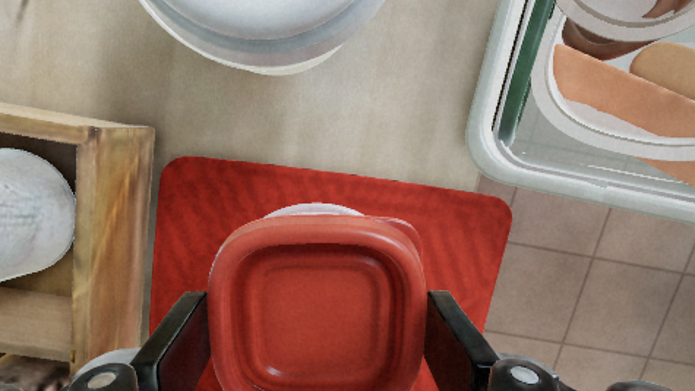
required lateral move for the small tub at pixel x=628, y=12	Right.
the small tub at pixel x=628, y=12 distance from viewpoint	22 cm.
